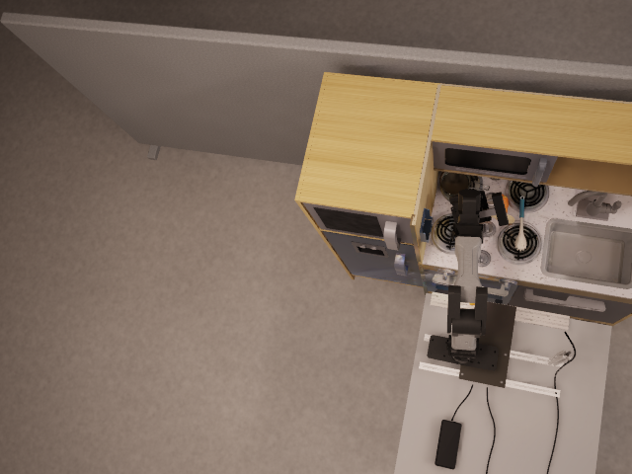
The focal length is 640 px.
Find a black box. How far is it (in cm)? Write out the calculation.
Pixel: (448, 432)
Edges: (444, 467), (452, 421)
Apparent size = sqrt((452 - 444)**2 + (467 - 421)**2) = 47 px
Actual size ~ 12.9 cm
Distance = focal length * actual size / apparent size = 640 * 12.9 / 47 = 175.7 cm
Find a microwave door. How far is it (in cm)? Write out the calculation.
Pixel: (533, 172)
Edges: (433, 157), (550, 171)
Apparent size = sqrt((550 - 433)**2 + (171 - 157)**2) = 118 px
Actual size ~ 30.9 cm
Distance = focal length * actual size / apparent size = 640 * 30.9 / 118 = 167.6 cm
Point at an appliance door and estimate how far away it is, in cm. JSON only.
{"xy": [354, 220], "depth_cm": 175.7}
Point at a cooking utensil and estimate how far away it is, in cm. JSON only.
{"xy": [519, 244], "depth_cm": 194.4}
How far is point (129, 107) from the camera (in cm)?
257.7
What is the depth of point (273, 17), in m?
3.093
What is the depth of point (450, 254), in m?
2.018
